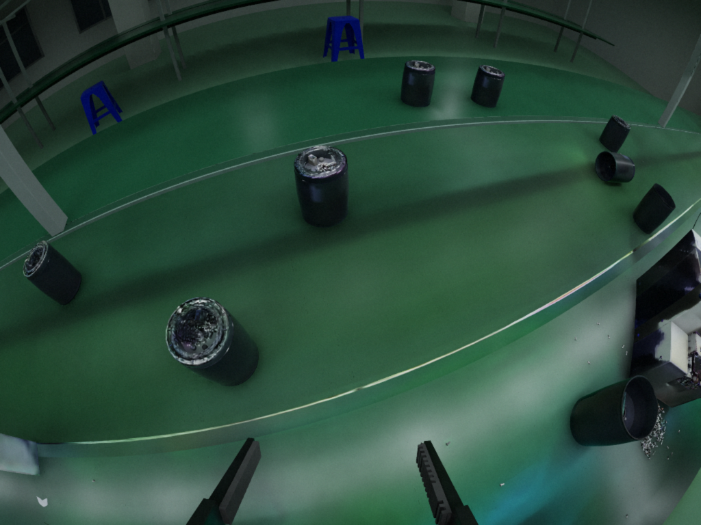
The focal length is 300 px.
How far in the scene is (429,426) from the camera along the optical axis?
0.269m

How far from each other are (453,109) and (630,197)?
48.5cm

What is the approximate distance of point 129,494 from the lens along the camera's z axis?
20.5 cm

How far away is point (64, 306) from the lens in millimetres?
336

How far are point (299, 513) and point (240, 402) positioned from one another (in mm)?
134

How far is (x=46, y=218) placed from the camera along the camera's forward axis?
369mm

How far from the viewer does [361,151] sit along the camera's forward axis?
1.673ft

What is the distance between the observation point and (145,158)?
513mm

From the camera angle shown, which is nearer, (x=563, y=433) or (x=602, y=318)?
(x=563, y=433)

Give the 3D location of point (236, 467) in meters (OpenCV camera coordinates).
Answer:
(-0.053, 0.096, 0.112)

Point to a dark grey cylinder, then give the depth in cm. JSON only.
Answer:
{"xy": [211, 347], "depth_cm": 22.8}

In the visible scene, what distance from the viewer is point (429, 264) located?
384 millimetres

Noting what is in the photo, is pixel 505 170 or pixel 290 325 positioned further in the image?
pixel 505 170

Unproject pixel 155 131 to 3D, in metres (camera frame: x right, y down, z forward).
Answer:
(-0.469, -0.315, 0.573)

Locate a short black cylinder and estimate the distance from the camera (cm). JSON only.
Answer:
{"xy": [331, 207], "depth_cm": 38.1}

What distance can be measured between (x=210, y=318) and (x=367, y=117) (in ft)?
1.597

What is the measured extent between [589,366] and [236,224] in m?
0.529

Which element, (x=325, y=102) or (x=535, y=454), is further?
(x=325, y=102)

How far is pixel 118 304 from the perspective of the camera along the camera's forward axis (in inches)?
13.55
